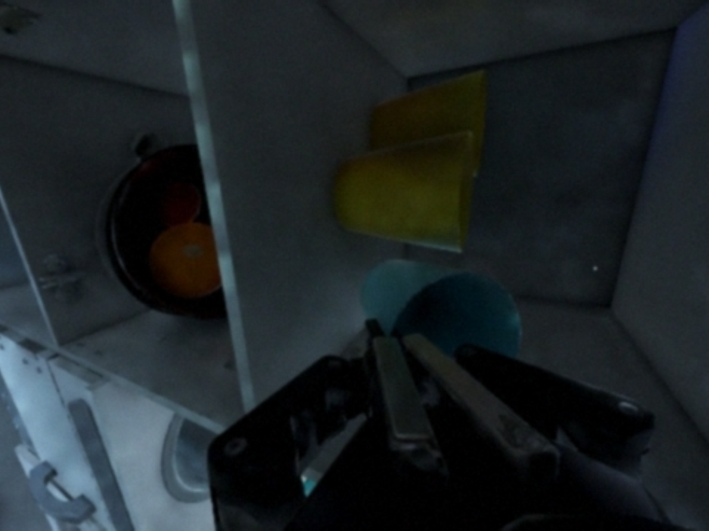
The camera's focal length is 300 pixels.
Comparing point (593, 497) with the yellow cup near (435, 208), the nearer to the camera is point (593, 497).
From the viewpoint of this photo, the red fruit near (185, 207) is 28 cm away.
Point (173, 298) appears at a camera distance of 29 cm.
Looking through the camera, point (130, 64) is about 25 cm away.
